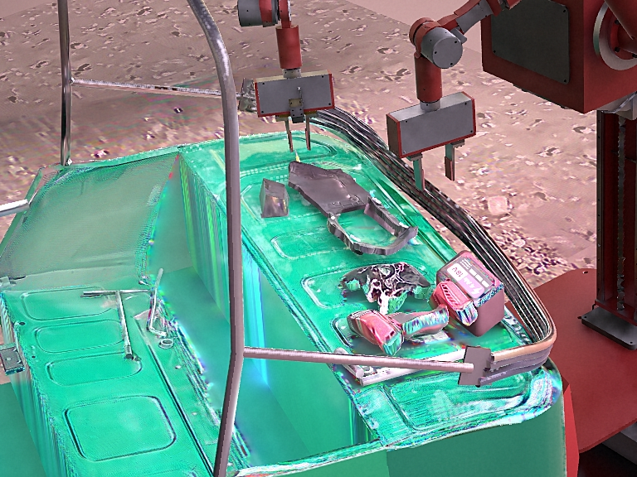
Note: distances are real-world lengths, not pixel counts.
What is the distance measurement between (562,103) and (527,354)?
0.79m

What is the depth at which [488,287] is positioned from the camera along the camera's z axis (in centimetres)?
295.5

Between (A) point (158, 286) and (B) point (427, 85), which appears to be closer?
(B) point (427, 85)

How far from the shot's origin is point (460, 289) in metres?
2.96

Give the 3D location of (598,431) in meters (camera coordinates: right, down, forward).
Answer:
(0.601, 0.416, 3.595)

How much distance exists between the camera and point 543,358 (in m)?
2.81

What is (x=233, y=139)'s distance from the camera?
2367 mm

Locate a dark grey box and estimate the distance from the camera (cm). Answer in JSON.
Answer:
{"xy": [272, 200], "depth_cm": 335.8}

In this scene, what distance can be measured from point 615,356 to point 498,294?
0.97 m

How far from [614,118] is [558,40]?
45.8 centimetres

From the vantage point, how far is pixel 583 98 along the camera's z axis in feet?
10.89

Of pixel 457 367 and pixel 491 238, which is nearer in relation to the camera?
pixel 457 367

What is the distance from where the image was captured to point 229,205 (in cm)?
241.5

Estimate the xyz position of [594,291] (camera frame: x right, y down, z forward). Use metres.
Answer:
(0.670, 0.130, 4.073)

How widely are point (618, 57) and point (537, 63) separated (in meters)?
0.18

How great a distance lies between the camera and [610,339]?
12.765 feet

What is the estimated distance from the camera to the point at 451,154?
10.081ft

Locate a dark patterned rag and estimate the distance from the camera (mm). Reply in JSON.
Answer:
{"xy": [395, 281], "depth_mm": 3045}

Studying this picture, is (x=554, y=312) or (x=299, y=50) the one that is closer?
(x=299, y=50)
